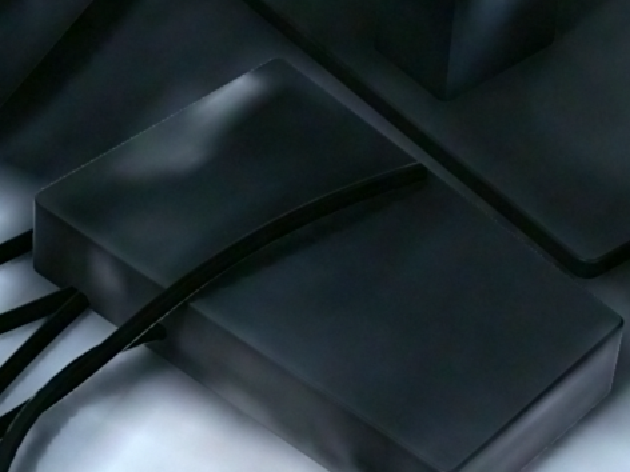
[request] Give me the range from the camera to the spot at pixel (66,175).
[reply] about 95.7 cm
[request] Would the spot at pixel (473,32) be more than 40 cm from the camera in this shot?
[reply] yes
[request] What's the camera depth reading for the spot at pixel (486,319)?
[reply] about 89.1 cm
[request] So how far away from us is the spot at pixel (530,427) in this picture?
[reply] about 87.9 cm
[request] Estimate the true distance between the spot at pixel (112,51) and the spot at pixel (66,175).
[reply] about 5.0 cm
